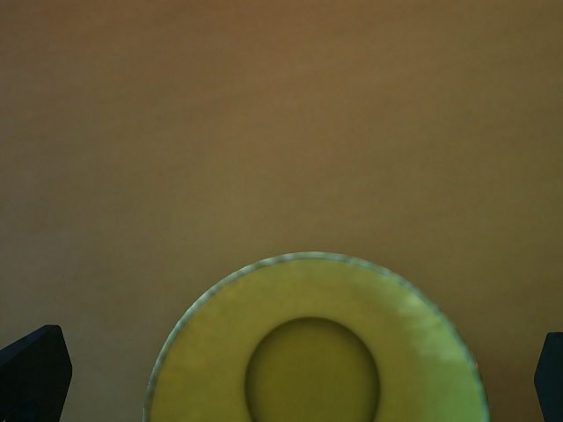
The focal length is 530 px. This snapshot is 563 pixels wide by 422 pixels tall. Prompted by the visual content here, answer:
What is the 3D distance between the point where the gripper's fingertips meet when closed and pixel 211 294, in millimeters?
25

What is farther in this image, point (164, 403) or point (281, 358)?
point (281, 358)

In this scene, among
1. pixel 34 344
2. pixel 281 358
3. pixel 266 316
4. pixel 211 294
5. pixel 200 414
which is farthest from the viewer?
pixel 281 358

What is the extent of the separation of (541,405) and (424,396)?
4.4cm

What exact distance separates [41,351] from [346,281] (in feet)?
0.240

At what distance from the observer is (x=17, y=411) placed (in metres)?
0.101

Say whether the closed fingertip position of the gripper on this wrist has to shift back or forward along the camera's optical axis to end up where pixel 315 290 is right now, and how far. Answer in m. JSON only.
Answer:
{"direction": "forward", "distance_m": 0.043}

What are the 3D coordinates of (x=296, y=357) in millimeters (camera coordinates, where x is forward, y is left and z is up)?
(197, -6, -54)

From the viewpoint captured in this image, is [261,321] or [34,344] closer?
[34,344]

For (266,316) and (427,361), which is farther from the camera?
(266,316)

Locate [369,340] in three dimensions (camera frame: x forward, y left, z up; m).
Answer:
(0.187, -0.031, -0.046)

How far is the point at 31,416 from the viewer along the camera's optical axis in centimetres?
10.1

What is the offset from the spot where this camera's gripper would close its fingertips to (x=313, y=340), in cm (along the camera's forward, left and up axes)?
(8.7, -0.8, -1.9)

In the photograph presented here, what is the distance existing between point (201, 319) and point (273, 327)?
0.237 ft

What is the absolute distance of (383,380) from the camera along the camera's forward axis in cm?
18.8

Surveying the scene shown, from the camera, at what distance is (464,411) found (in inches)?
4.84

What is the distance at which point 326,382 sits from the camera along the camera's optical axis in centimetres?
19.4

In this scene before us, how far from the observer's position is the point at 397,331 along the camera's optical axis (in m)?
0.152

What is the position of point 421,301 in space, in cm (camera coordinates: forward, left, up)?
(12.1, -3.2, -2.1)

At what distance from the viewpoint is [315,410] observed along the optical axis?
19.2 cm

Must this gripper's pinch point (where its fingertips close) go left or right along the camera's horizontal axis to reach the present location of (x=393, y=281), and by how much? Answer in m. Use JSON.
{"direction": "right", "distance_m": 0.022}

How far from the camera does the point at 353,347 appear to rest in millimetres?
196

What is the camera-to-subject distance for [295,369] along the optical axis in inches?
7.70

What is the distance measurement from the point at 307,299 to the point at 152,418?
6.5 centimetres

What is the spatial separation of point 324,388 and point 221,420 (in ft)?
0.149

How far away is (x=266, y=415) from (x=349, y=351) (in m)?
0.038

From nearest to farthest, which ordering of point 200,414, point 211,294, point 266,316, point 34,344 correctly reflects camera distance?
point 34,344, point 211,294, point 200,414, point 266,316
